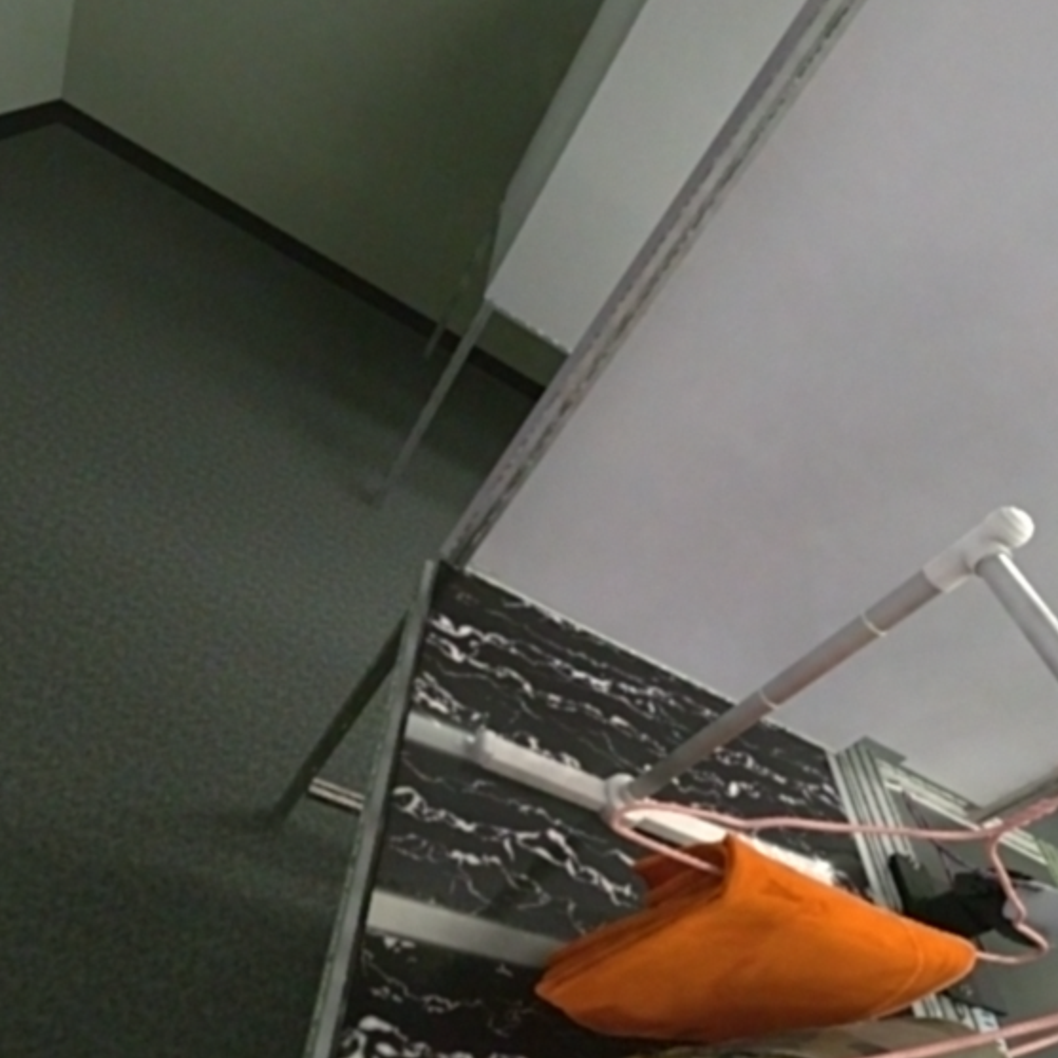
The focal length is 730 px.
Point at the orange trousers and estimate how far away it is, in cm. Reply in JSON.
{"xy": [745, 935], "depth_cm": 49.2}
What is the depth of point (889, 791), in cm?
120.0
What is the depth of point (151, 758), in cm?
138.7
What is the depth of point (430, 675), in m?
0.820
